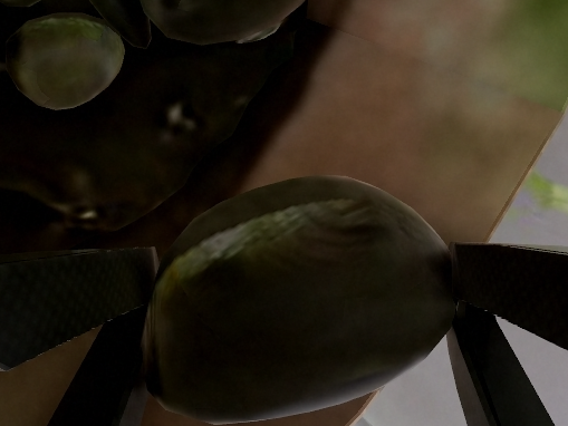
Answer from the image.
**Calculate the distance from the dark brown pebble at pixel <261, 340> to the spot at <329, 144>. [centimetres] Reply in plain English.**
The distance is about 8.3 centimeters.

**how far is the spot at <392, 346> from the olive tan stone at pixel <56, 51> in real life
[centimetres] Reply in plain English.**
It's about 7.9 centimeters.

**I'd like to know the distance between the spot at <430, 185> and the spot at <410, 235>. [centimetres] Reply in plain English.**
I get 4.9 centimeters.

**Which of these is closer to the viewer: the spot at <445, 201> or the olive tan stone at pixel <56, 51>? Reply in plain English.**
The olive tan stone at pixel <56, 51>, I think.

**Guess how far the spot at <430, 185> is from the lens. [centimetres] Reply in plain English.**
About 12.1 centimeters.

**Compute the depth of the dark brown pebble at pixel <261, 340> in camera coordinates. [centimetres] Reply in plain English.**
I'd say 6.5 centimeters.

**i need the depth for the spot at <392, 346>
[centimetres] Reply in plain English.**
The depth is 7.0 centimeters.

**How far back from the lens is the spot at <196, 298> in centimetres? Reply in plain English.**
I'd estimate 6.8 centimeters.

